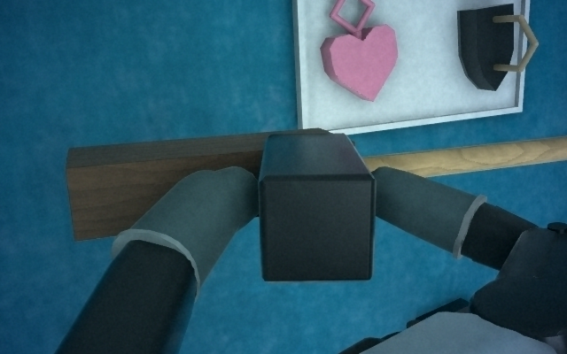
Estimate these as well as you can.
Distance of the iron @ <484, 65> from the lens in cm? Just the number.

33.8

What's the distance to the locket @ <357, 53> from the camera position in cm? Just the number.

30.9

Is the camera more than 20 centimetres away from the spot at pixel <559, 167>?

yes

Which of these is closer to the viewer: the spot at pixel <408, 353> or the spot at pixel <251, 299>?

spot at pixel <408, 353>

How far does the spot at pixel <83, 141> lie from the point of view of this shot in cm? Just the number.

28.5

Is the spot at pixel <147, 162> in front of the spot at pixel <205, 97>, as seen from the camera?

yes

